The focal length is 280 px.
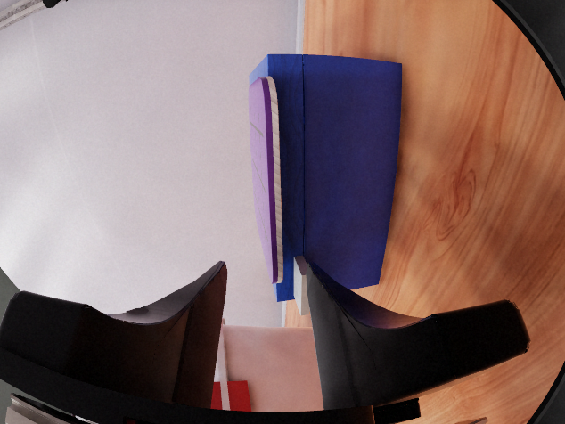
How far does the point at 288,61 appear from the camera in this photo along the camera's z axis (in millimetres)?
137

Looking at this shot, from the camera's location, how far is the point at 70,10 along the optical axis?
26.2 centimetres

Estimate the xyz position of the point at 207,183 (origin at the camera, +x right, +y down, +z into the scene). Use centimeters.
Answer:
(-14.7, -5.6, 52.7)

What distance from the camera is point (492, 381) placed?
9.0cm

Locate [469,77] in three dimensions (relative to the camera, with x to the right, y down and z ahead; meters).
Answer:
(0.087, -0.063, 0.099)

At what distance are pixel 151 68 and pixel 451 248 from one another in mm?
454

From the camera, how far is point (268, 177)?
0.129 metres

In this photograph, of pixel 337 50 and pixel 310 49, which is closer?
pixel 337 50

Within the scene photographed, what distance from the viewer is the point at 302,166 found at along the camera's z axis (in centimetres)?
16.3

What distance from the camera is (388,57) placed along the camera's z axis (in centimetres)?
16.1

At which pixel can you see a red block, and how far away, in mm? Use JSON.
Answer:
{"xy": [236, 394], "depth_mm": 271}

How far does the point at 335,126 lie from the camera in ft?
0.514

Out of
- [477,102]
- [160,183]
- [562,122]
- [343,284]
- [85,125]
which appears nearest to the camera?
[562,122]

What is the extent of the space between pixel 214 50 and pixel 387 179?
1.140 feet

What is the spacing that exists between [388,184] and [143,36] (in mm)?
408

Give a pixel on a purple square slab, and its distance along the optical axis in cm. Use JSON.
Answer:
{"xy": [269, 195], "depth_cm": 13.2}

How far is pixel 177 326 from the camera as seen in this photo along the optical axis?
0.237ft

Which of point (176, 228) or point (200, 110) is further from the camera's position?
point (176, 228)

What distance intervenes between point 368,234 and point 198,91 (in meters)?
0.363
